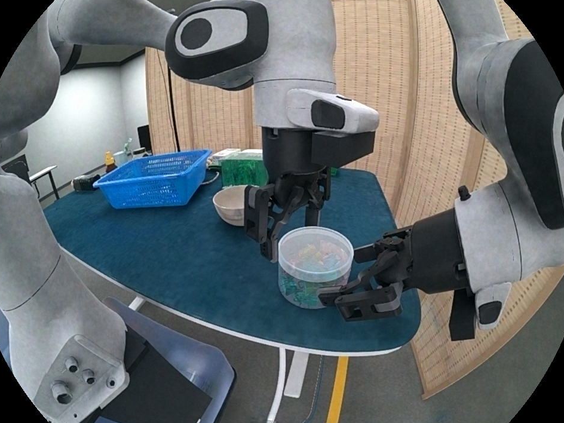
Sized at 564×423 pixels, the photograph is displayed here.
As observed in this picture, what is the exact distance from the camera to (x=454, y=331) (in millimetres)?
127

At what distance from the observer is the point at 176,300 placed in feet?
0.885

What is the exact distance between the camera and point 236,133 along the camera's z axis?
1.429 meters

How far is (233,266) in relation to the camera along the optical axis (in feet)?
1.113

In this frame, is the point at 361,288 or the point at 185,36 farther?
the point at 361,288

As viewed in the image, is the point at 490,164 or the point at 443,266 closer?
the point at 443,266

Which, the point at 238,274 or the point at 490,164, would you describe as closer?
the point at 238,274

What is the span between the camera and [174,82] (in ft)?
4.354

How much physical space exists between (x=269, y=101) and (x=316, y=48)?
0.227ft

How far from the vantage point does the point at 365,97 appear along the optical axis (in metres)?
0.995

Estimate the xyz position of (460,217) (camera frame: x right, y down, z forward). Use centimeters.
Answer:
(13.7, 0.4, 12.4)

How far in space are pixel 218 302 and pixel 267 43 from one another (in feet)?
1.026

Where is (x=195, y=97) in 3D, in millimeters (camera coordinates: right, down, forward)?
(-648, -863, 1369)

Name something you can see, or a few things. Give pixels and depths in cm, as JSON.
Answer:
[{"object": "blue basket", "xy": [180, 180], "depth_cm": 48.5}]

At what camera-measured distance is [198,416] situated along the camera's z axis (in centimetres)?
30.8

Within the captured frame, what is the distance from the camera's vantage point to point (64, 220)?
1.543ft

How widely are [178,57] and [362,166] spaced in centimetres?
118.4

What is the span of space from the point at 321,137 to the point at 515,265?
0.598 feet
